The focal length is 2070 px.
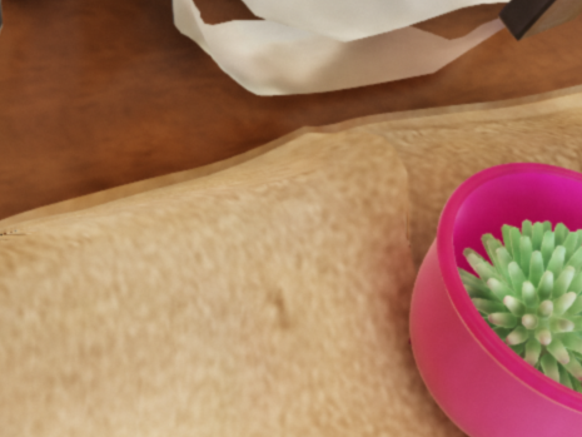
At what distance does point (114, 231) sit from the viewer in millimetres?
353

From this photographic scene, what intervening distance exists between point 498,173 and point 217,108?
69mm

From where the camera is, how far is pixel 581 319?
0.38 m

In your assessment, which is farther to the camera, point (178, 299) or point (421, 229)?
point (421, 229)

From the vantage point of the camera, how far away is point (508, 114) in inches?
18.42

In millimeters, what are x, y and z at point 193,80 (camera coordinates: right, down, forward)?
(-21, -29, 436)

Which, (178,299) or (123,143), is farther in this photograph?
(123,143)

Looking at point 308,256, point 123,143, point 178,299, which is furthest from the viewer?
point 123,143

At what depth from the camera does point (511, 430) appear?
0.38 meters

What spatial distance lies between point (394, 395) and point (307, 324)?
0.077 ft

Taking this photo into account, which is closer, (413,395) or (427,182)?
(413,395)

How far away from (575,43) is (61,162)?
15.1 cm

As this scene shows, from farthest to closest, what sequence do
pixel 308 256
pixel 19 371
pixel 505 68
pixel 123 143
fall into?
pixel 505 68, pixel 123 143, pixel 308 256, pixel 19 371

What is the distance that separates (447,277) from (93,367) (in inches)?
2.74

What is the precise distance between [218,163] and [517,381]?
0.08m

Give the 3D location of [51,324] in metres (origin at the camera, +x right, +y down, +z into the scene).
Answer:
(-0.039, 0.017, 0.336)

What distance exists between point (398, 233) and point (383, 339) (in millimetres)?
22

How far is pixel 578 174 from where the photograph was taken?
40.5 centimetres

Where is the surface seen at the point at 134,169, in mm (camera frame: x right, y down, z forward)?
(-31, -10, 413)

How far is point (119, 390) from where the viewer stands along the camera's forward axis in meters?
0.35

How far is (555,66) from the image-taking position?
0.49 m

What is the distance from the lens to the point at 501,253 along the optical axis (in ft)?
1.24

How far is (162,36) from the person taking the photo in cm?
44.1
